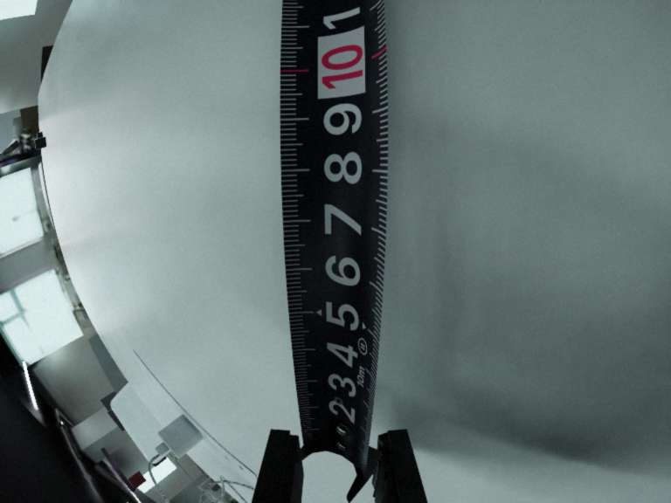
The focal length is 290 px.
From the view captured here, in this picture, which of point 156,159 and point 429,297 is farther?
point 156,159

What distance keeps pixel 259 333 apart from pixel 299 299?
0.072 meters

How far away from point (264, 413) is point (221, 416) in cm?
9.8

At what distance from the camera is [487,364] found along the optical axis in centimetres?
7.0

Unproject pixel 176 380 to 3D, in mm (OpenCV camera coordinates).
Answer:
(-174, 141, 268)

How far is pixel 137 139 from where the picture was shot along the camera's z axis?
0.137m

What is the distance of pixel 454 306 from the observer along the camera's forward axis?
7.0cm

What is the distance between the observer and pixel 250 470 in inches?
10.49

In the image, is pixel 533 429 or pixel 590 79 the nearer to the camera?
pixel 590 79

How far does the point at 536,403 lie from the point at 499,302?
0.124ft

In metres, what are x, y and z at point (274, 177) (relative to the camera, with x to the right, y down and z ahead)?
(-0.019, -0.023, 0.088)

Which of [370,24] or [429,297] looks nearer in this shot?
[370,24]

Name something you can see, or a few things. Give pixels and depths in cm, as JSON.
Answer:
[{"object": "white charger plug", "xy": [182, 437], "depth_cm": 30.7}, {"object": "black tape measure", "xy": [345, 46], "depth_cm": 4.5}]

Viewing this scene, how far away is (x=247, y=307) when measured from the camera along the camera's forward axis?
4.83 inches

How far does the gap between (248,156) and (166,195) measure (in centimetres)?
7.2

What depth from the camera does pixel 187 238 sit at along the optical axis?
0.134m

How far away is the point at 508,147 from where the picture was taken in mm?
51

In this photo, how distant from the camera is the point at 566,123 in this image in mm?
42
